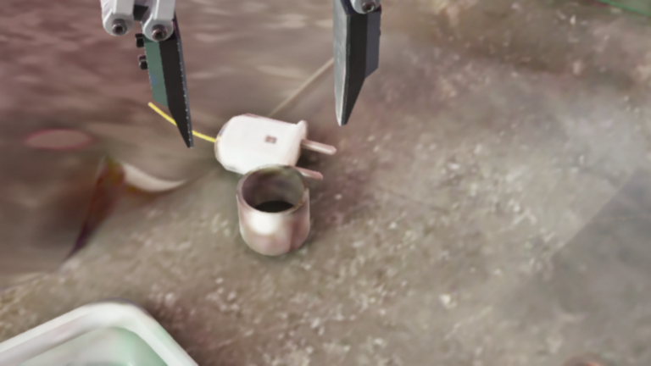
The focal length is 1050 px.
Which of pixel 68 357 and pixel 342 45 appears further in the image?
pixel 68 357

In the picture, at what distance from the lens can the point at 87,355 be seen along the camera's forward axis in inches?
15.95

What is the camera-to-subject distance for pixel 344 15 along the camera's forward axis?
0.368 meters

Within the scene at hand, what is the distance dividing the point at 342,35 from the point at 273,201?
0.346 feet

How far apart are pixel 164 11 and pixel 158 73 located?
34mm

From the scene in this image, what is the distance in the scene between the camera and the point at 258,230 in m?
0.433

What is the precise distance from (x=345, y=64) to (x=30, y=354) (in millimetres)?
163

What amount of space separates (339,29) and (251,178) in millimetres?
90

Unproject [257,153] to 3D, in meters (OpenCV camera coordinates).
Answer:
(-0.030, -0.013, 0.467)

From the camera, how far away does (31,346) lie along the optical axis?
0.401m

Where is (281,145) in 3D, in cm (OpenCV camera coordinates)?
(-1.9, -1.7, 47.0)

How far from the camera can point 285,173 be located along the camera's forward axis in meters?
0.446

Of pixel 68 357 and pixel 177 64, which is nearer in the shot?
pixel 177 64

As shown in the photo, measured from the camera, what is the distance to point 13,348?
0.397m

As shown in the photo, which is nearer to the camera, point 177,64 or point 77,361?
point 177,64

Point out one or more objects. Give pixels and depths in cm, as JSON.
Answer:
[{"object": "white plug", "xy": [268, 138], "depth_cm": 47.3}, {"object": "metal ring", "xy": [280, 224], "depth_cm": 42.9}]

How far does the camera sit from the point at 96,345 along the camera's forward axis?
0.408 metres

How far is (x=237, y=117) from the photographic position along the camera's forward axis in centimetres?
48.4
